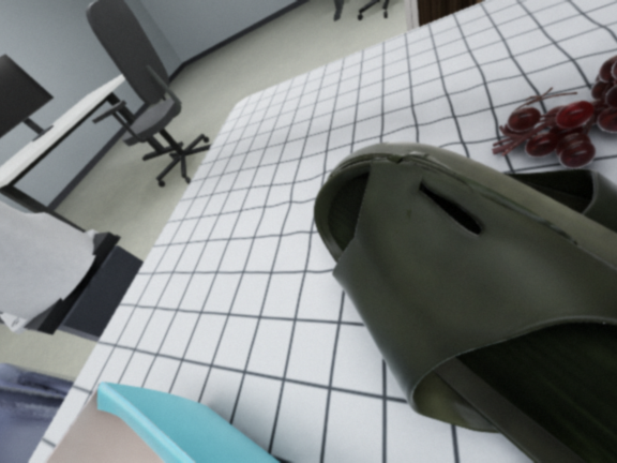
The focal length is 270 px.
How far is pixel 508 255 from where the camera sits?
0.343 feet

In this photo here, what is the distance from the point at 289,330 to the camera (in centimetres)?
23.1

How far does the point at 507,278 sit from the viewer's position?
10.0 centimetres

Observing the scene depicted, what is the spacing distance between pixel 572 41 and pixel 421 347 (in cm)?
40.7

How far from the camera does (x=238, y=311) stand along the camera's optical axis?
264 mm

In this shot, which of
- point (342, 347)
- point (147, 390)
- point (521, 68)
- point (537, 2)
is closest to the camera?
point (147, 390)

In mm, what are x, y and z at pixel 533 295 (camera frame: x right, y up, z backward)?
(74, -21, -93)

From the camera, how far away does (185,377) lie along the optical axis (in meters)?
0.24

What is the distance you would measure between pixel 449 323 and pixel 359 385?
110mm

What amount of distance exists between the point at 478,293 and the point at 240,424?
19.5 centimetres

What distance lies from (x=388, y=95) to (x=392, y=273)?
0.35 metres

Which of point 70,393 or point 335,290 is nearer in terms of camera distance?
point 335,290

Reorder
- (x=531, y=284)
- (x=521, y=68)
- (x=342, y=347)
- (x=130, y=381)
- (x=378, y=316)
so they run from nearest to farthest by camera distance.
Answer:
(x=531, y=284) → (x=378, y=316) → (x=342, y=347) → (x=130, y=381) → (x=521, y=68)

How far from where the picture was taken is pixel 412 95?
1.214ft

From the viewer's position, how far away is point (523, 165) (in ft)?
0.80

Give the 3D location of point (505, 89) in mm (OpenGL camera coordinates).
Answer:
(215, 156, -308)

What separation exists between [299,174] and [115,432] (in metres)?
0.31

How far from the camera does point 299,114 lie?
0.47 metres

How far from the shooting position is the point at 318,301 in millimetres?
238

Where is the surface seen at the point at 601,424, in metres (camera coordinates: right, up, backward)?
(0.120, -0.080, -0.118)

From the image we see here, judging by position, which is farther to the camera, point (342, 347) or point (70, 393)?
point (70, 393)

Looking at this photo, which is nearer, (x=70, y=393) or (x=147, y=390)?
(x=147, y=390)

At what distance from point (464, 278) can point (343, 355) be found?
125 millimetres
